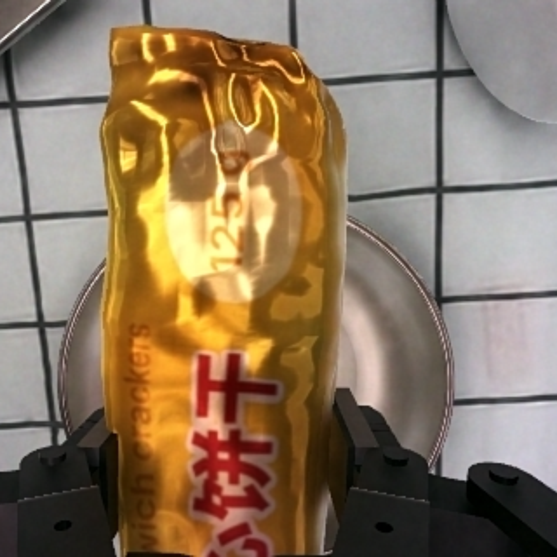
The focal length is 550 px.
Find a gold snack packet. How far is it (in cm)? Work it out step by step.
Pixel: (263, 258)
Endpoints: (102, 290), (342, 290)
Apparent size = 342 − 102 = 240 px
Actual size ≈ 4.8 cm
Distance from the camera = focal length × actual size / apparent size = 550 × 4.8 / 240 = 11.0 cm
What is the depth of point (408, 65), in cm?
17.6
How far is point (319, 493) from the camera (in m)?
0.124
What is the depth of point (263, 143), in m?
0.101
